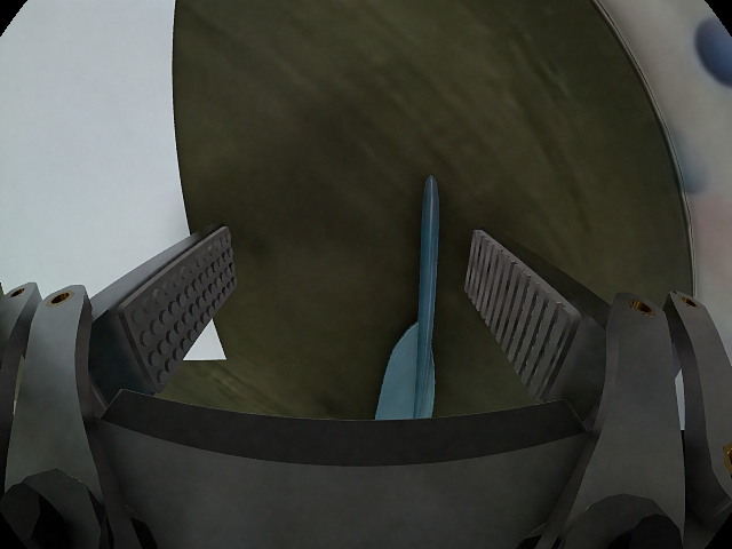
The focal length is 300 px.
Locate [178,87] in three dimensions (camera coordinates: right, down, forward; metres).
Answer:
(-0.080, -0.080, 0.094)

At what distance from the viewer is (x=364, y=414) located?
0.158 metres

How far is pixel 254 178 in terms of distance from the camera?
4.40 inches

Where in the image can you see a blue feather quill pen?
[404,378]

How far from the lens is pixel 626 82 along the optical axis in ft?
0.335

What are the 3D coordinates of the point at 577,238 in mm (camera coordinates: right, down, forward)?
(113, -19, 132)

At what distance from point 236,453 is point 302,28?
0.136 metres

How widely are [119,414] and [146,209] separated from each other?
0.401 ft

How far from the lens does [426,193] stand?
0.112m

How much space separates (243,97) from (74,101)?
103 mm

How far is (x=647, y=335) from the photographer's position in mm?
28

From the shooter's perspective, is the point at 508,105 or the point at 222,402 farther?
the point at 222,402

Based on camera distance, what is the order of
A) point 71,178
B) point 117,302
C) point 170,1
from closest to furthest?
point 117,302, point 170,1, point 71,178

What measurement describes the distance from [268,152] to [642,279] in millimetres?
241

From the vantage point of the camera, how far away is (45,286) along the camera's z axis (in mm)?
113

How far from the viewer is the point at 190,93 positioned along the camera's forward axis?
0.095m

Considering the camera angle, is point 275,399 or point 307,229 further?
point 275,399

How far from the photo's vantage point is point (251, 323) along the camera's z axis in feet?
0.437
